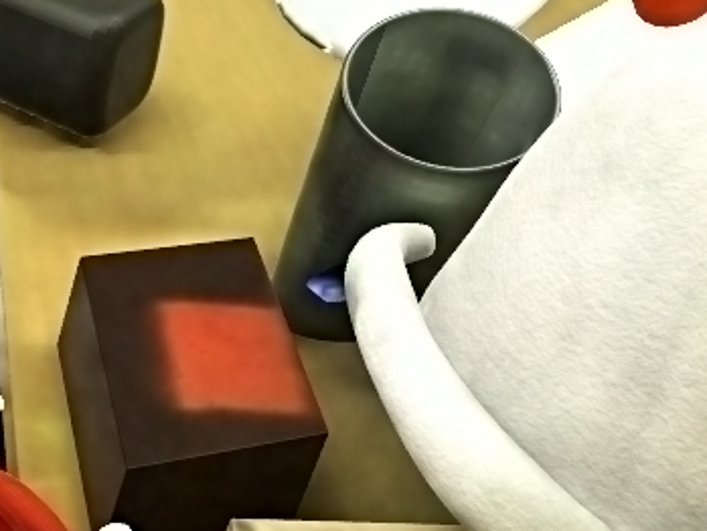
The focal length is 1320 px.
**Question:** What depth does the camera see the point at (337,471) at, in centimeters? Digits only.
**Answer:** 52.9

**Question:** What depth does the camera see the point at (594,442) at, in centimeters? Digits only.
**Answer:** 44.7

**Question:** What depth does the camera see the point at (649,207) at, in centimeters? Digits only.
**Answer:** 42.7

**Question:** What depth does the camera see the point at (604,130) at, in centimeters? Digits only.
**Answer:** 44.7

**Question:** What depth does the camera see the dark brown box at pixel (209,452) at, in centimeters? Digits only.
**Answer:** 45.5

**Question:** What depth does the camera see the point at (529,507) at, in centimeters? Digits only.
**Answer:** 44.9

